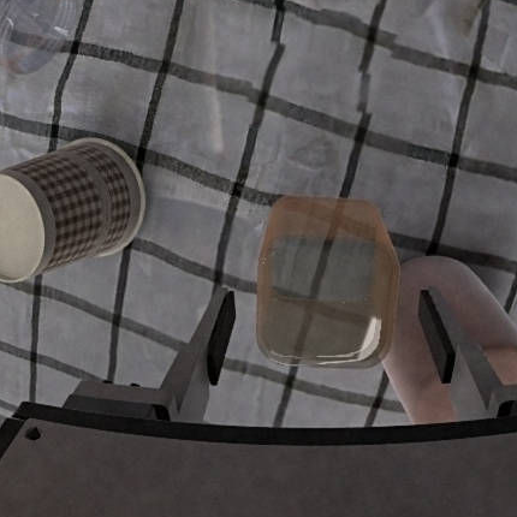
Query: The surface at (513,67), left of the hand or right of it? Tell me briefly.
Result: The answer is right.
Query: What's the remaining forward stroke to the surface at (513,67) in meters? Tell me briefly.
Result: About 0.108m, forward only.
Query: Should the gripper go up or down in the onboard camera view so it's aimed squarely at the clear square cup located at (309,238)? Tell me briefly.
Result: The gripper should go up.
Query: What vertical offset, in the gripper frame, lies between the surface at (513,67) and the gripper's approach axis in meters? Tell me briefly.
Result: 0.092m up relative to the gripper axis.
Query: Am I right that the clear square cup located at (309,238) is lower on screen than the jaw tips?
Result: No.
